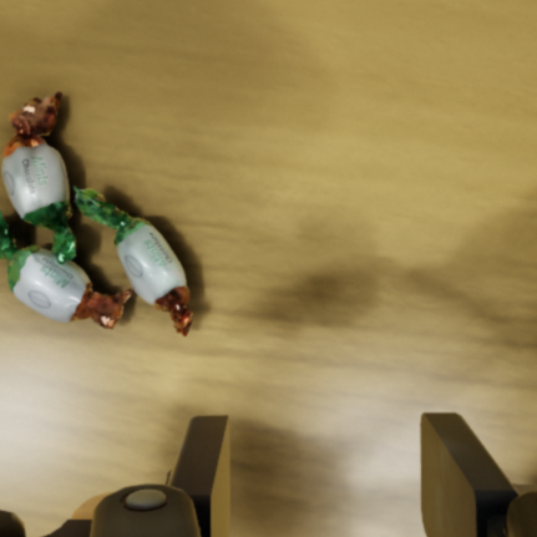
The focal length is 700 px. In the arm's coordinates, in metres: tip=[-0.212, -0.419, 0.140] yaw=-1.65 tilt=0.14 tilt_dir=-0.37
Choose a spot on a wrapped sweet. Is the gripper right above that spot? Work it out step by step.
Wrapped sweet: at (26, 180)
Where the gripper would land: (292, 387)
Gap right in the picture ≈ -0.085 m
Gap up in the picture ≈ 0.068 m
Picture right, in the arm's axes = (cos(yaw), sin(yaw)) = (cos(-1.65), sin(-1.65)) = (-0.079, -0.997)
Picture up, in the arm's axes = (-sin(yaw), cos(yaw)) = (0.997, -0.079)
Move = gap right * picture right + gap up * picture up = -0.085 * (-0.079, -0.997) + 0.068 * (0.997, -0.079) = (0.075, 0.079) m
Target = tip + move = (-0.212, -0.419) + (0.075, 0.079) = (-0.137, -0.340) m
Distance to move = sqrt(0.075^2 + 0.079^2) = 0.109 m
Lined up (within 0.02 m)? 0.109 >= 0.02, so no
